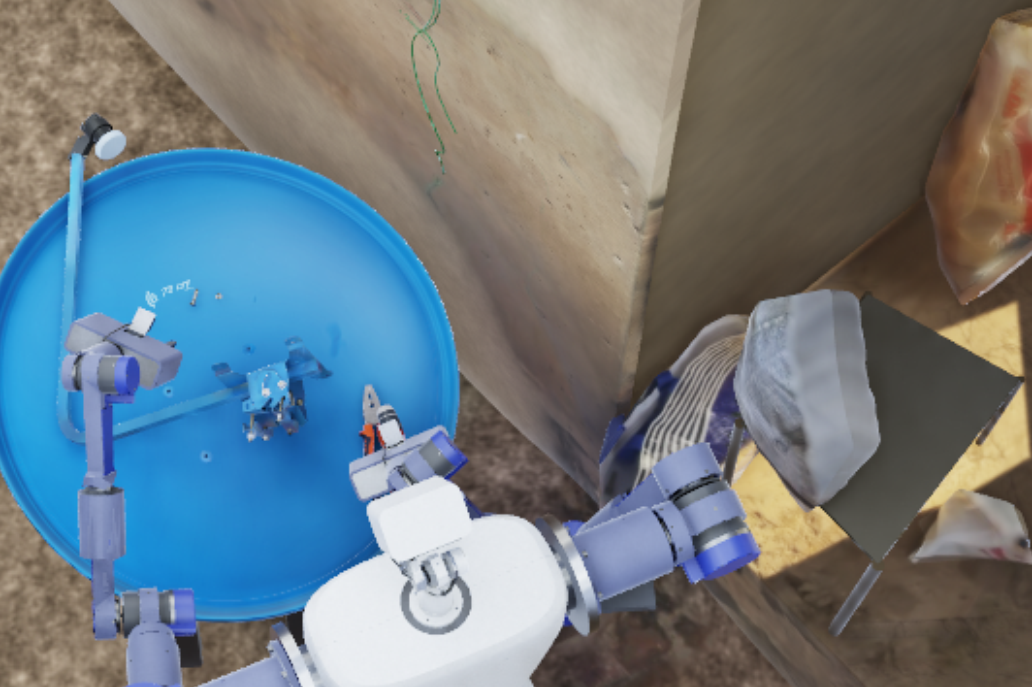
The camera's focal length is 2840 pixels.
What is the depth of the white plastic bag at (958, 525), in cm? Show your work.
True size ≈ 17.7 cm
Edges: (919, 525), (1025, 527)
Apparent size = √((1025 - 919)² + (527 - 525)²) = 106 px
Distance = focal length × true size / apparent size = 2840 × 17.7 / 106 = 474.2 cm
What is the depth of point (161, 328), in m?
4.324
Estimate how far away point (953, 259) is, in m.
4.986
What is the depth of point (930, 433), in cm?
453.9
